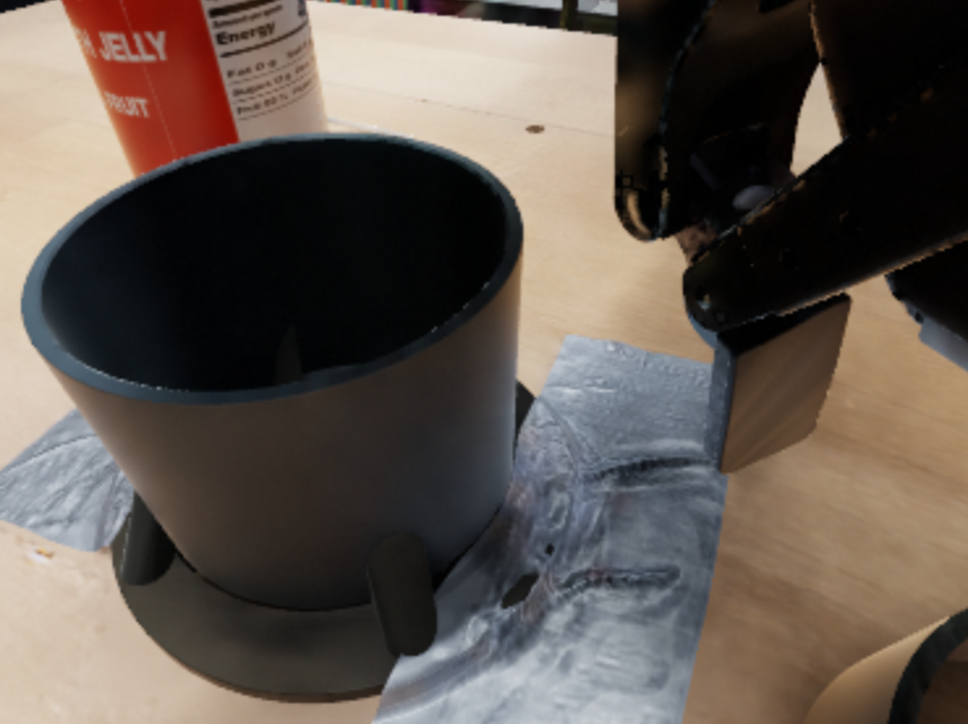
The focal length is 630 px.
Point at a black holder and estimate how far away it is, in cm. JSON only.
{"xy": [320, 291], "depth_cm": 15.7}
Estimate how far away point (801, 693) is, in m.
0.11
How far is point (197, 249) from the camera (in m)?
0.14
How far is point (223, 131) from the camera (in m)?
0.19
